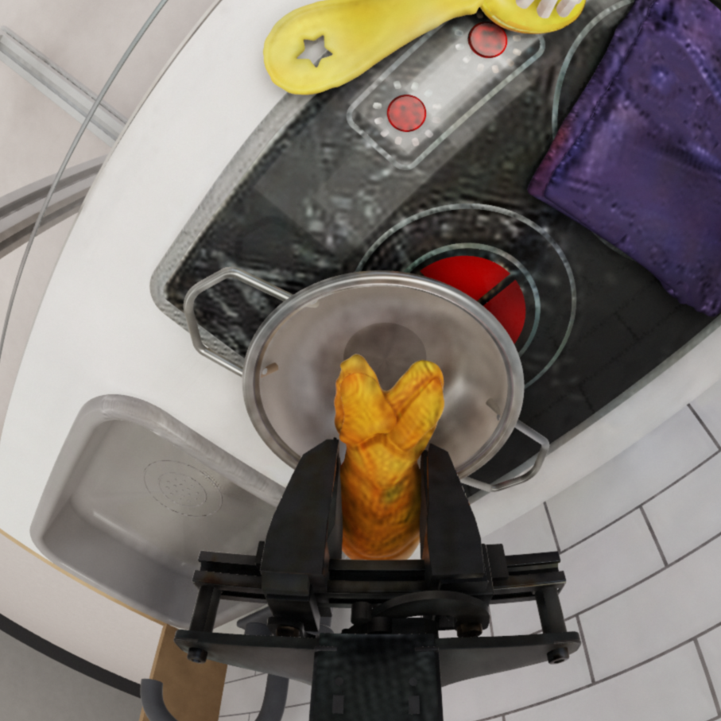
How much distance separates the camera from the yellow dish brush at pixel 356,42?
About 113 mm
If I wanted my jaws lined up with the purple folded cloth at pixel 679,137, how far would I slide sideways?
Right 103 mm
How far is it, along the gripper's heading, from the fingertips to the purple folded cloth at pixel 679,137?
About 43 mm
